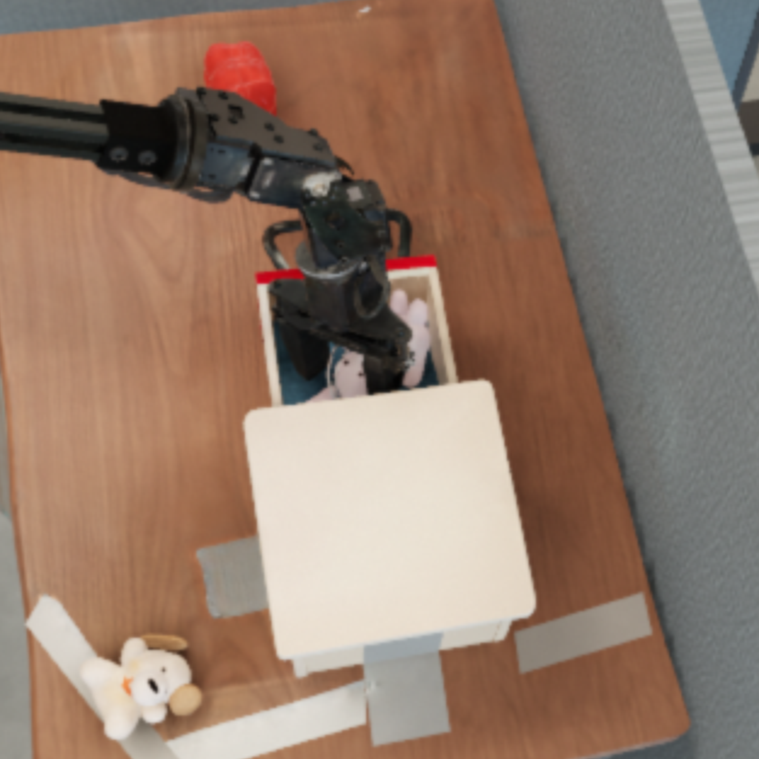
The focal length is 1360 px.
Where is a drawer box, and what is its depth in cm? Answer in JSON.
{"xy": [425, 476], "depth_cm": 80.8}
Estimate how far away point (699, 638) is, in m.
0.843
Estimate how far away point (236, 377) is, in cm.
92.8
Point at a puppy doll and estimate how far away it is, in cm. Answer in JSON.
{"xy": [107, 685], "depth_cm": 81.6}
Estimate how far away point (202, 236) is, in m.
0.965
